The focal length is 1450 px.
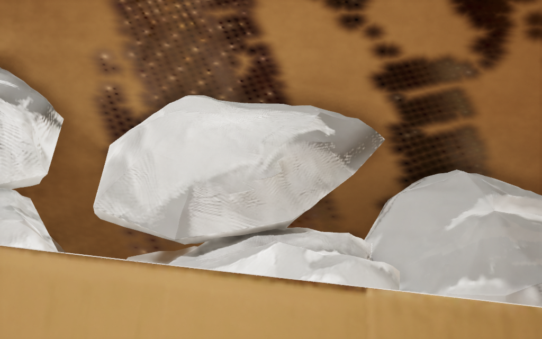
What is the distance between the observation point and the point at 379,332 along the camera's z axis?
0.998 feet

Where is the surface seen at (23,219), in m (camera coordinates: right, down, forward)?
(-0.079, 0.016, 0.465)

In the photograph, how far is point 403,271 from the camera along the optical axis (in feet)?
1.581

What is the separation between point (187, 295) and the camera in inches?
12.08

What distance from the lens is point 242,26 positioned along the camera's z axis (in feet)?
1.553

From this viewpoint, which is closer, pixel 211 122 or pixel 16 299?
pixel 16 299

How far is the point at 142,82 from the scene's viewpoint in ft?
1.646

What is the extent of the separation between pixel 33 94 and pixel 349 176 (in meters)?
0.110

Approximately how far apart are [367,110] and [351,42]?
35 millimetres

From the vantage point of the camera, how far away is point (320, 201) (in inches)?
21.42

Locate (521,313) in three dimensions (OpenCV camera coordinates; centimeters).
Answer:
(5.3, 3.1, 30.7)

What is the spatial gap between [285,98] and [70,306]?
0.677ft

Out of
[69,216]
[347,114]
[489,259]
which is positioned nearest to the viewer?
[489,259]

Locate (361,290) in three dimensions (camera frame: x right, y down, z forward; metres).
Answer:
(0.019, 0.026, 0.308)

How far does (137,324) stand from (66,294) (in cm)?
1.7

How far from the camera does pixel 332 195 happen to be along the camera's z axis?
54.0 centimetres

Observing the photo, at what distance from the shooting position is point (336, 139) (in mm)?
483

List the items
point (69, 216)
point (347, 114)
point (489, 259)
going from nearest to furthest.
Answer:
point (489, 259) → point (347, 114) → point (69, 216)

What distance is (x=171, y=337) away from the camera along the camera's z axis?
30.3 centimetres

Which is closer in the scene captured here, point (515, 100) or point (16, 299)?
point (16, 299)

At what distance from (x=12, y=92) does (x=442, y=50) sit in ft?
0.469

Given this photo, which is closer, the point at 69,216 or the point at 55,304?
the point at 55,304

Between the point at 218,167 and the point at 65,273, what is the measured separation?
16.5cm
